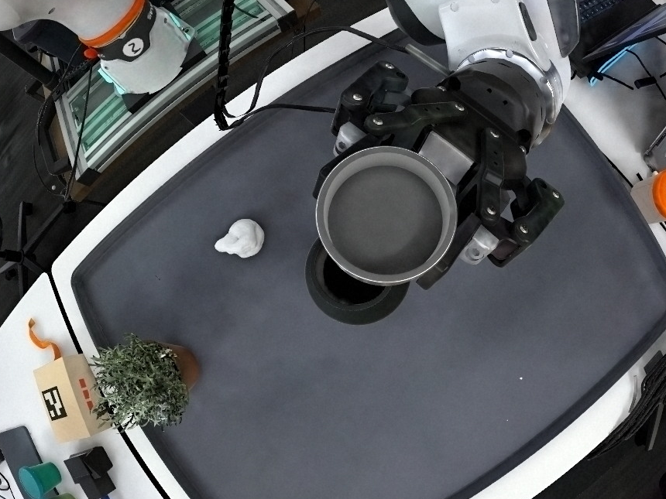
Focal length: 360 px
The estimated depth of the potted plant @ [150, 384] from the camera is 365 mm.
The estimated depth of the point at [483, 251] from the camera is 153 mm.
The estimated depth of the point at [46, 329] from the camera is 531 mm.
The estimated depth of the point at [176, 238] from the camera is 498 mm.
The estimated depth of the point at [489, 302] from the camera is 431 mm.
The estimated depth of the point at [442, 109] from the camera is 180 mm.
